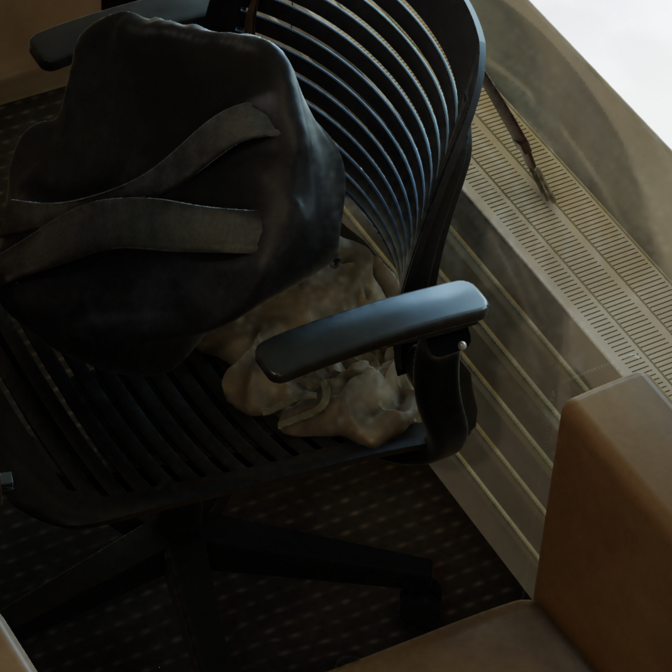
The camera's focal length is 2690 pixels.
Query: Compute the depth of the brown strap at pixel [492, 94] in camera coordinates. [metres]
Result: 2.81
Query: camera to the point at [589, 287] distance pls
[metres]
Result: 2.77
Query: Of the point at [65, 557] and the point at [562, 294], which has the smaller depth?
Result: point at [562, 294]
